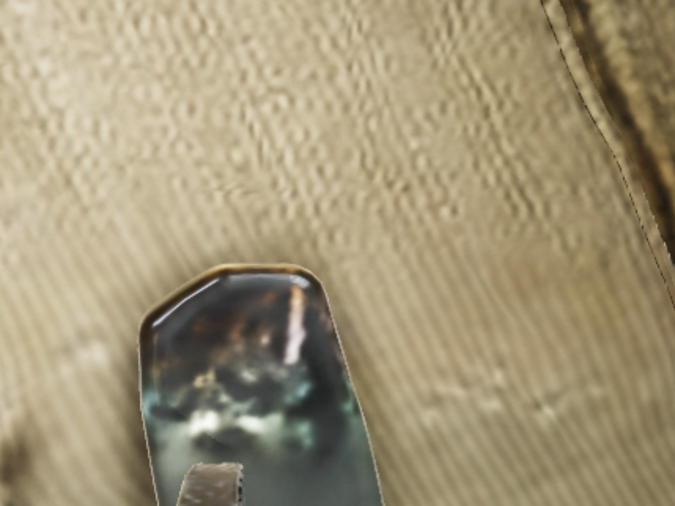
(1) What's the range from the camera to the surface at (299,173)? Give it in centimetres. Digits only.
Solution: 28.0
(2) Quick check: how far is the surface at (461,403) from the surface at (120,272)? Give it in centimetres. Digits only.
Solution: 9.0
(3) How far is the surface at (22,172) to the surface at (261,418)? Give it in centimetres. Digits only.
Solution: 8.0
